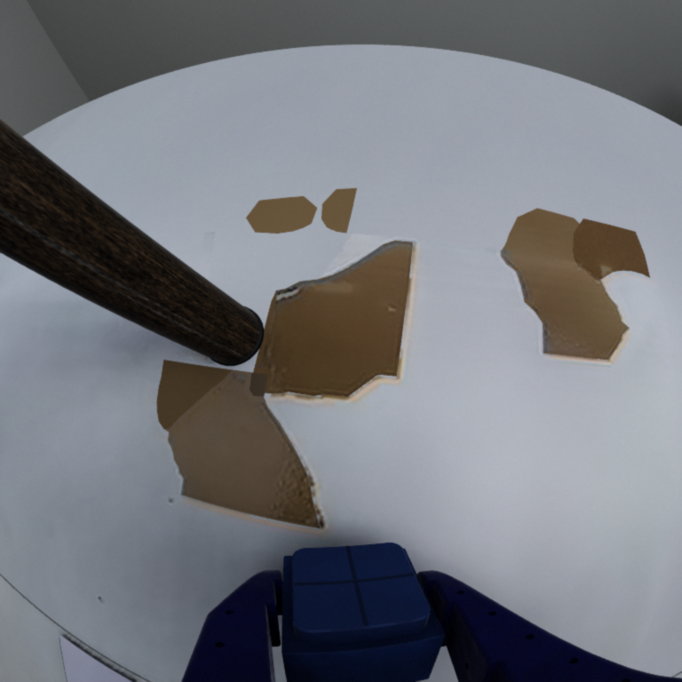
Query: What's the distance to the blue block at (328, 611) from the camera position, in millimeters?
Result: Close to 50 millimeters.
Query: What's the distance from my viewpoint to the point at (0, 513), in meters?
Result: Depth: 0.103 meters.
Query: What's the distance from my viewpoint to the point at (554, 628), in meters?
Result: The point at (554, 628) sits about 0.075 meters away.
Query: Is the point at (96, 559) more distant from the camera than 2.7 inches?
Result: yes
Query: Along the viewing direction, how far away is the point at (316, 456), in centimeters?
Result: The point at (316, 456) sits about 10.6 centimeters away.
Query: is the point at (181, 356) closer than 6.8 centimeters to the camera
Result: no
